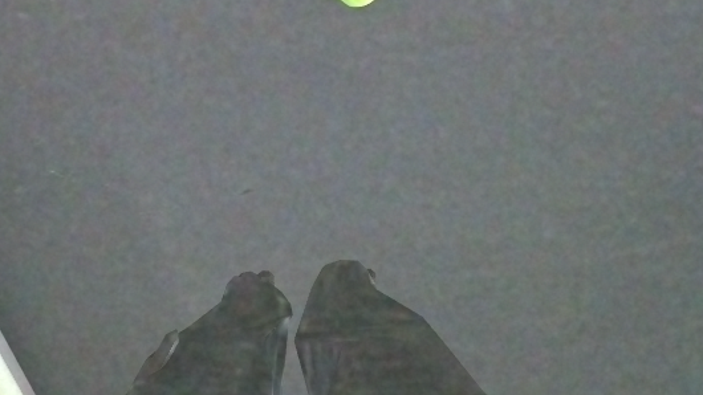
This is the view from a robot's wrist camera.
- Compute the depth of the spot at (555, 43) in camera coordinates.
(A) 8.9 cm (B) 15.0 cm (C) 25.2 cm (D) 5.3 cm
- (C)
- From where this photo was taken, how far away is the spot at (72, 208)?
(A) 14.2 cm (B) 7.5 cm (C) 26.8 cm
- (C)
- Say the depth of the spot at (165, 127).
(A) 25.4 cm (B) 11.8 cm
- (A)
- Compute the depth of the spot at (431, 150) in camera coordinates.
(A) 26.9 cm (B) 5.8 cm (C) 57.9 cm (D) 12.5 cm
- (A)
